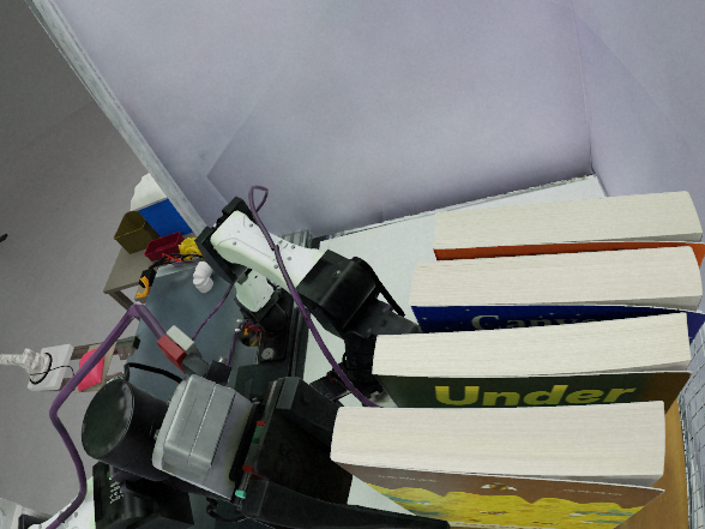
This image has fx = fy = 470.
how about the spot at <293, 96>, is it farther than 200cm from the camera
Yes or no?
no
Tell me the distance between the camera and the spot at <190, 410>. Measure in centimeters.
20.2
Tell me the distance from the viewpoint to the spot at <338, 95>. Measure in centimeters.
94.6
